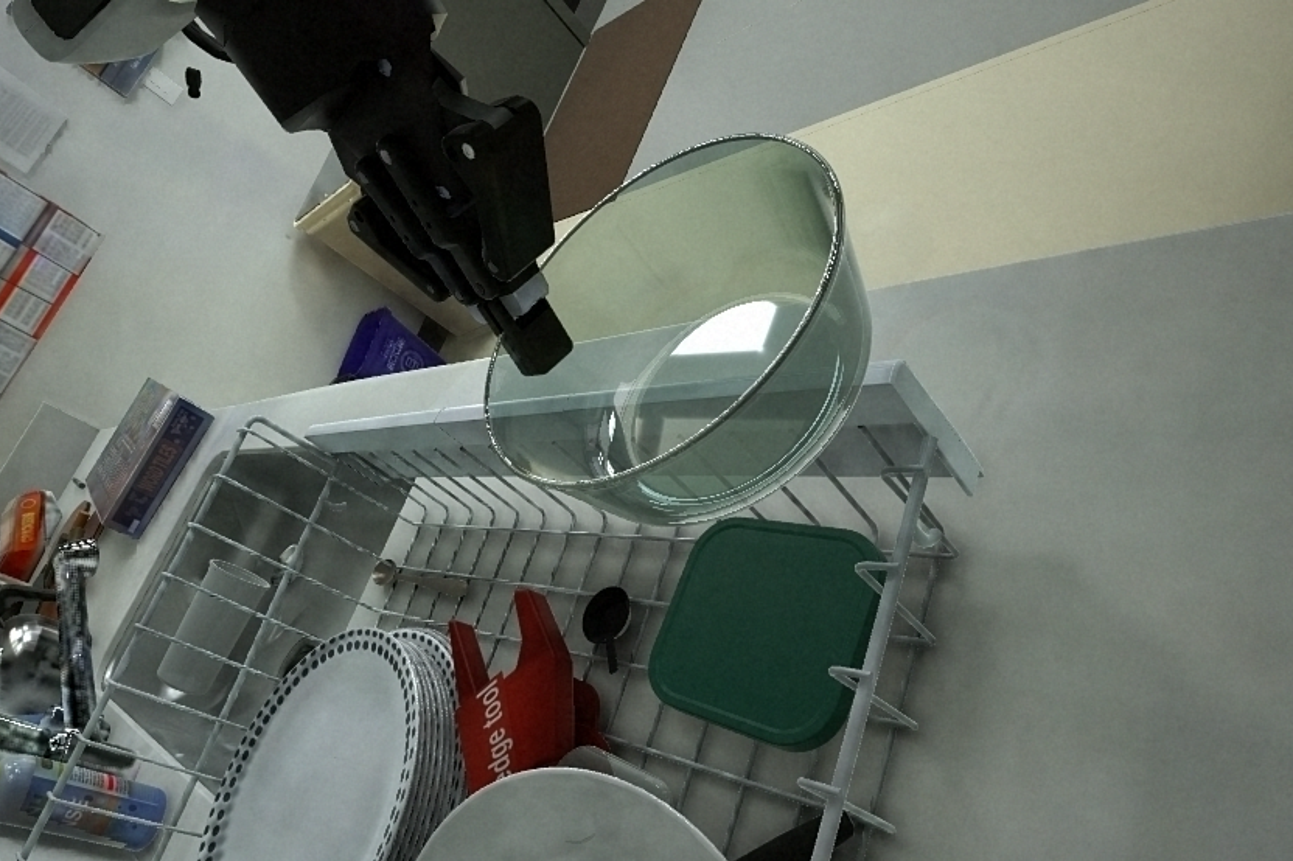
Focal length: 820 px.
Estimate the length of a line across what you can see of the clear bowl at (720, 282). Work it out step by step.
Physical size ≈ 13.9 cm
Edge pixels: (596, 506), (808, 146)
Size in pixels = sqrt((808 - 596)^2 + (506 - 146)^2) = 418 px
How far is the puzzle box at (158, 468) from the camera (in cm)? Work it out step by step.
Physical size ≈ 26.7 cm
Edge pixels: (123, 534), (194, 403)
Size in pixels = sqrt((194 - 123)^2 + (534 - 403)^2) = 149 px
Distance = focal length * physical size / size in pixels = 820 * 26.7 / 149 = 146.9 cm
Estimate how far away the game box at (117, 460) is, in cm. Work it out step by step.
Physical size ≈ 26.5 cm
Edge pixels: (93, 501), (164, 385)
Size in pixels = sqrt((164 - 93)^2 + (501 - 385)^2) = 136 px
Distance = focal length * physical size / size in pixels = 820 * 26.5 / 136 = 159.8 cm
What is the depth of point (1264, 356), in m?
0.361
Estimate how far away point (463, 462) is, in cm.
68.1
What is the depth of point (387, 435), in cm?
64.9
